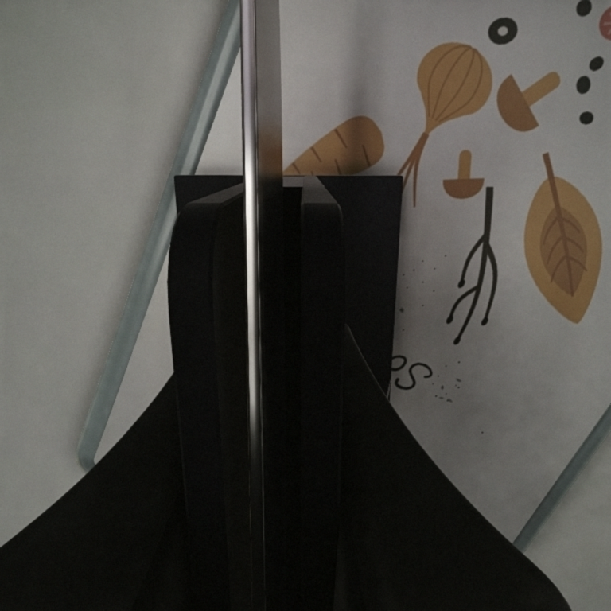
Input: I need the depth offset of the spot at (550,570) relative to the knife at (264,555), please. No need to be exact.
Output: 8 inches.
Input: the depth at the spot at (599,22)? No need to be exact.
Output: 7 inches.
Input: How much distance separates the camera from the spot at (550,351)? No need to be exact.
Output: 8 inches.
Input: What is the distance between the camera and the spot at (573,233)? No need to be exact.
Output: 8 inches.
Input: Is the distance from the camera to the spot at (42,157) smaller than the distance from the camera to the spot at (208,569)? Write 1 for yes and 0 for no.
Output: 0
Input: Give me the depth of the spot at (504,277). No need to be exact.
Output: 8 inches.
